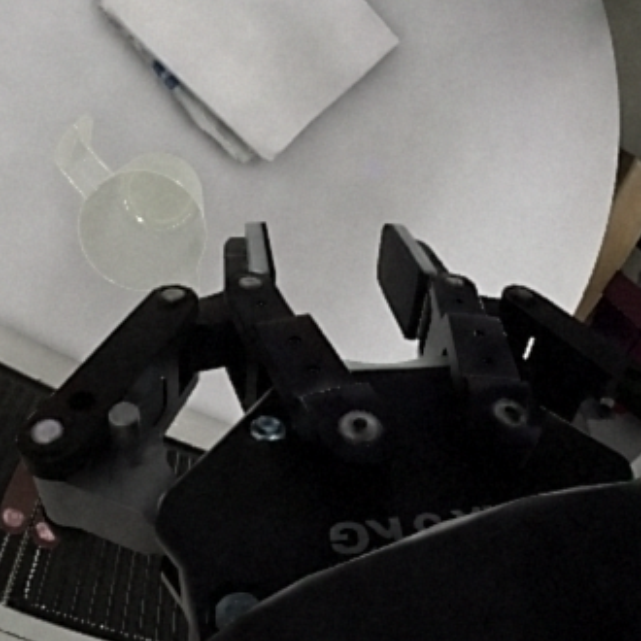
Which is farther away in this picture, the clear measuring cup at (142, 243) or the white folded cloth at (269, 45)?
clear measuring cup
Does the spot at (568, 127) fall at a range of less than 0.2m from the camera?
No
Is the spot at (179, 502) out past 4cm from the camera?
Yes
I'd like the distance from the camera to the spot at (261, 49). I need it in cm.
30.9
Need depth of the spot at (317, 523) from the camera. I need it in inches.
2.8
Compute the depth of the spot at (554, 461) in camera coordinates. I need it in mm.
84
